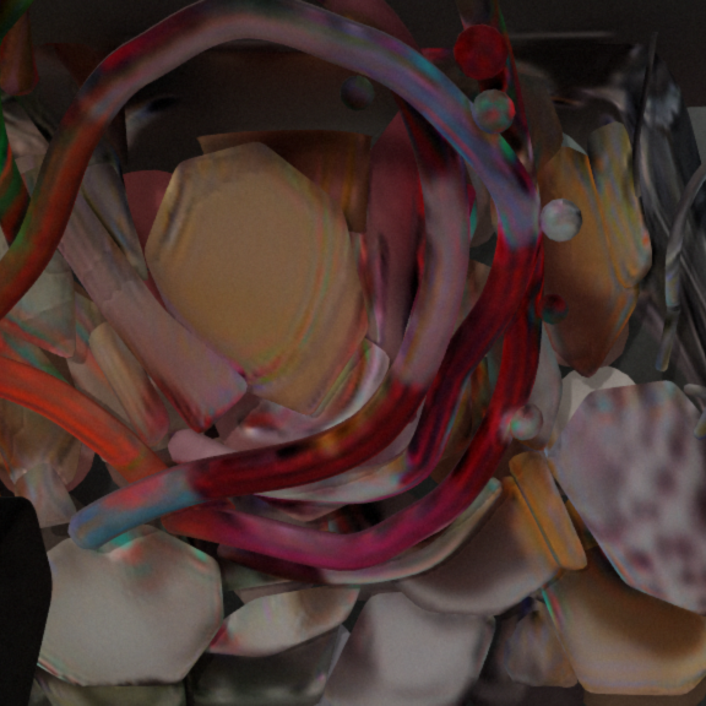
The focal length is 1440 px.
Question: Does the end effector have to travel left to line up with the peach shell seen at 233,271? Return JSON.
Answer: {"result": true}

Question: Is the spot at pixel 699,666 within a radius of 100 mm around the gripper fingertips? Return JSON.
Answer: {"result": false}

Question: Tell me the sideways offset of the long curved tube seen at 240,538 relative to the end effector. Measure in millimetres. Return JSON. Positive means right.
Answer: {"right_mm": -67}

Question: What's the along-axis gap between the gripper tips and the peach shell seen at 233,271 (millimetres)? Return JSON.
Answer: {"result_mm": 205}

